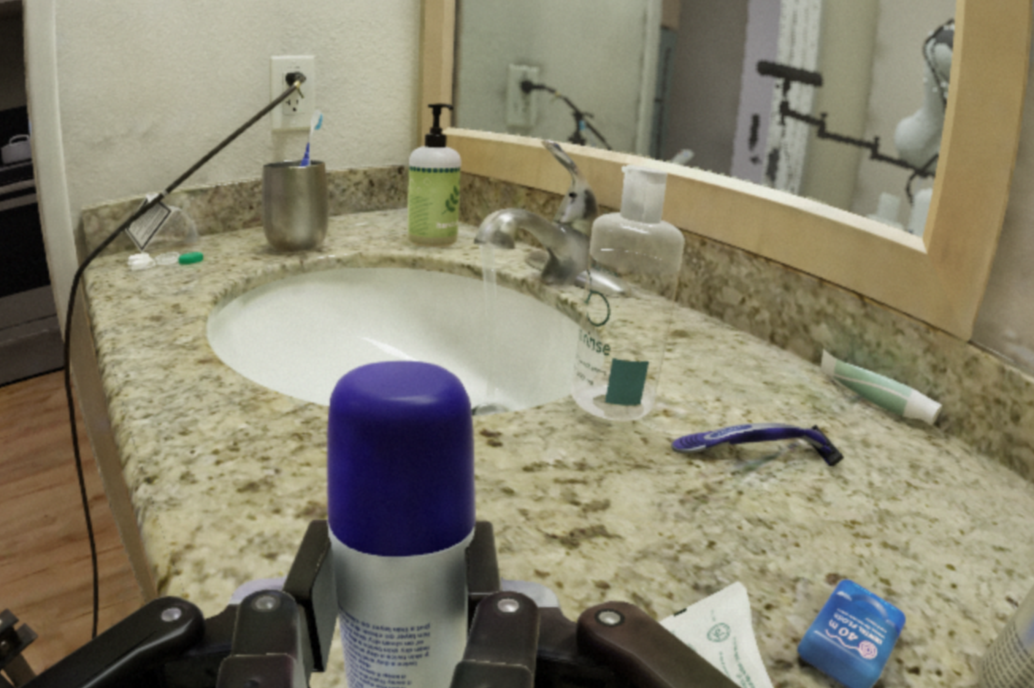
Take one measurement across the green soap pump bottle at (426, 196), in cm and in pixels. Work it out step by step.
Physical span ≈ 6.6 cm
Edge pixels: (407, 195), (459, 198)
Span in pixels = √((459 - 407)² + (198 - 195)²) = 52 px
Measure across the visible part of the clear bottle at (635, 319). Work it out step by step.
Physical span ≈ 5.6 cm
Edge pixels: (582, 310), (669, 325)
Span in pixels = √((669 - 582)² + (325 - 310)²) = 88 px
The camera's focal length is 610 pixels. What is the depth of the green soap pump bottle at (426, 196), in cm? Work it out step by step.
Distance = focal length · physical span / span in pixels = 610 · 6.6 / 52 = 77.4 cm
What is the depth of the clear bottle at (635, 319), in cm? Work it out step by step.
Distance = focal length · physical span / span in pixels = 610 · 5.6 / 88 = 38.8 cm
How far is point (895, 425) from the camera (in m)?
0.406
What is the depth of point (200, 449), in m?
0.348
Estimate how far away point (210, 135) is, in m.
0.779
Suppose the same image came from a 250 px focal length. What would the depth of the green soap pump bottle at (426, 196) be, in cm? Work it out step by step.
Distance = focal length · physical span / span in pixels = 250 · 6.6 / 52 = 31.7 cm
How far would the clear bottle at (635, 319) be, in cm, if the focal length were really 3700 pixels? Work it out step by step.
Distance = focal length · physical span / span in pixels = 3700 · 5.6 / 88 = 235.5 cm
